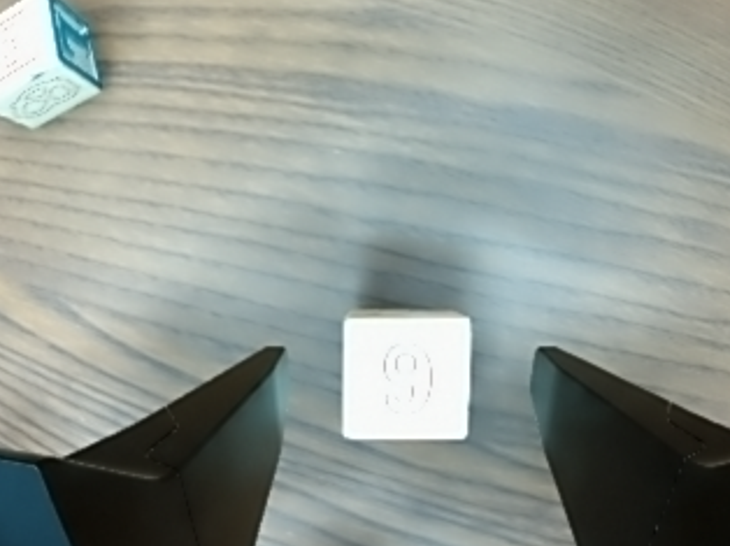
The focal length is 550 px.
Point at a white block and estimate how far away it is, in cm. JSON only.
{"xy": [410, 386], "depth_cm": 12.7}
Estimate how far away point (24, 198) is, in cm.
16.1
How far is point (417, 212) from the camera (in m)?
0.16
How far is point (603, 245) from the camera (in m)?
0.16
